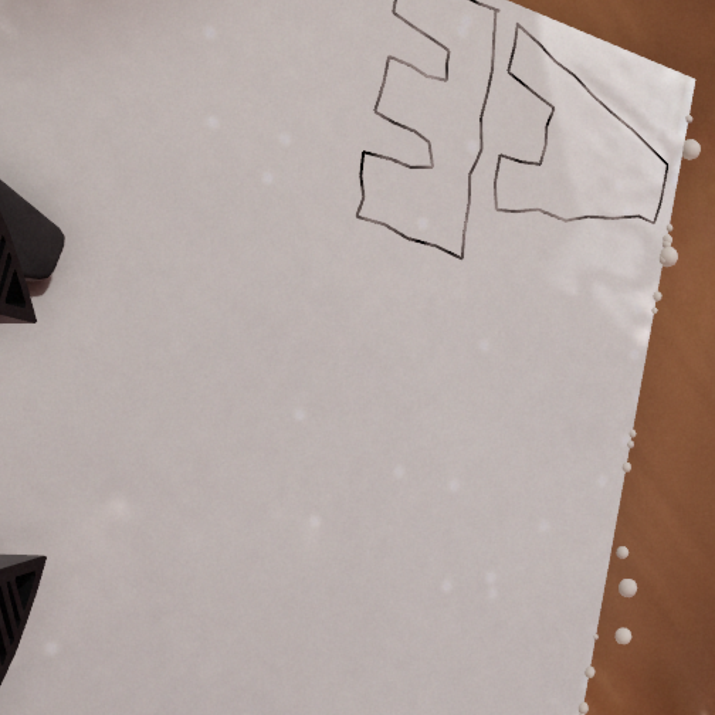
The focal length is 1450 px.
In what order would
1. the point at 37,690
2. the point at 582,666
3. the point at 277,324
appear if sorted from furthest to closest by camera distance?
1. the point at 582,666
2. the point at 277,324
3. the point at 37,690

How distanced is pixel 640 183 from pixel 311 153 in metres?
0.068

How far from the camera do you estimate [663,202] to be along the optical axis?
0.890 ft

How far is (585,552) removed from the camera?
0.849 ft

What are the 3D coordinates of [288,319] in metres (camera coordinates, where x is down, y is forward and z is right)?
(-0.006, 0.234, -0.011)

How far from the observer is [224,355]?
0.749 ft

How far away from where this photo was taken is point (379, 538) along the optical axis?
0.239 metres

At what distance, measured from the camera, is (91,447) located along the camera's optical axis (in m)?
0.218

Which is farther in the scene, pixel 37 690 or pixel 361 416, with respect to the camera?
pixel 361 416

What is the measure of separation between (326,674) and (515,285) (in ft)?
0.246

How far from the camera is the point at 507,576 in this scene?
0.823 feet

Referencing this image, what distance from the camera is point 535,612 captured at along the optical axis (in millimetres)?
253

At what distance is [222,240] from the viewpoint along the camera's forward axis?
0.752ft

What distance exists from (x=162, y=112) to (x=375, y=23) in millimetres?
42

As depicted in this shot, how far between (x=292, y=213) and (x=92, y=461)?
0.051 m

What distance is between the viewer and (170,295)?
0.225 m

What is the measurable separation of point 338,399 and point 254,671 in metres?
0.046

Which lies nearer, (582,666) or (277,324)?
(277,324)

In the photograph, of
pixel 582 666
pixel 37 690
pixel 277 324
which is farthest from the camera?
pixel 582 666

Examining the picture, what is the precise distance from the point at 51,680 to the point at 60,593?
0.013 metres

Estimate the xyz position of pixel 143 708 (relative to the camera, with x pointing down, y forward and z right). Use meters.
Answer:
(0.053, 0.219, -0.032)

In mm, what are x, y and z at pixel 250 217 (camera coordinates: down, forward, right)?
(-22, 232, -17)
